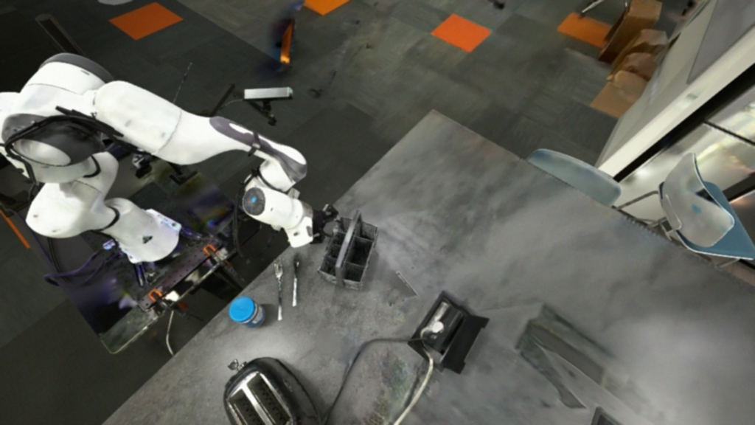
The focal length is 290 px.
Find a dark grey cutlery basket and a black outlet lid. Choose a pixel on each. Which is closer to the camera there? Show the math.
Dark grey cutlery basket: at (355, 240), depth ≈ 104.9 cm
Black outlet lid: at (459, 344), depth ≈ 94.2 cm
Compare the depths: 94.2 < 104.9
Closer: black outlet lid
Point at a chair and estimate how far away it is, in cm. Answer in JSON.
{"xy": [722, 230], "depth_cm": 139.5}
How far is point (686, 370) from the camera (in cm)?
95.7
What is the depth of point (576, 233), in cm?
119.7
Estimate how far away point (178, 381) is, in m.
0.882
